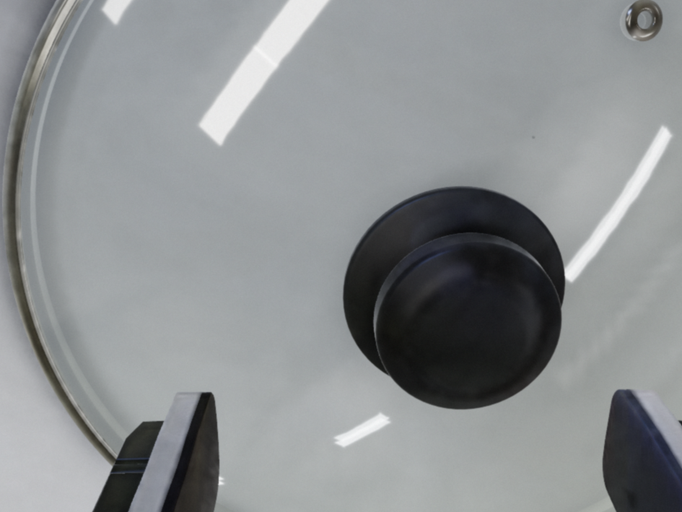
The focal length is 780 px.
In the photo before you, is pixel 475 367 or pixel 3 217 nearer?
pixel 475 367

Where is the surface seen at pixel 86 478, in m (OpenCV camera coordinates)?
(-0.087, 0.076, 0.265)

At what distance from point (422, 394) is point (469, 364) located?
0.015 meters

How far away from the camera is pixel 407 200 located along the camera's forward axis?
196 mm

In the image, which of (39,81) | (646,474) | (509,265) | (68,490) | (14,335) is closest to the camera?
(646,474)

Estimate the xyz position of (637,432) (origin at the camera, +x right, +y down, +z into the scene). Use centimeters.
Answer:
(5.0, 3.0, 13.0)

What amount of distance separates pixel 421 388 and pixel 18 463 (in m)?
0.151

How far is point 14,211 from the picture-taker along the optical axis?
21.4cm

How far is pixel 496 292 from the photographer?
17.9cm

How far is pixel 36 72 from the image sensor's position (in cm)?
20.0

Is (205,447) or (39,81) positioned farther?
(39,81)

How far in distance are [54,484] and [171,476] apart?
171mm

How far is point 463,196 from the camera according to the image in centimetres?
19.5

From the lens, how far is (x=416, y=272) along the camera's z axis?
18.0 centimetres

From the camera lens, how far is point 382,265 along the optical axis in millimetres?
198

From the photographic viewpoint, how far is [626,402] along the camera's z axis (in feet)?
0.443

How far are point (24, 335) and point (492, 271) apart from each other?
150mm

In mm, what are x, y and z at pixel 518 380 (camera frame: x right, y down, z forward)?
(44, 30, 190)

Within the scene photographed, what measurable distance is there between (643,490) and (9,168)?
0.173 m

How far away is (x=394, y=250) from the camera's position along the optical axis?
19.7 cm

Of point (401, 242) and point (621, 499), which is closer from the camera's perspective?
point (621, 499)

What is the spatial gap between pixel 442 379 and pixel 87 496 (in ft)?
0.484

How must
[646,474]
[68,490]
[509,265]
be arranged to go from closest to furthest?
[646,474]
[509,265]
[68,490]
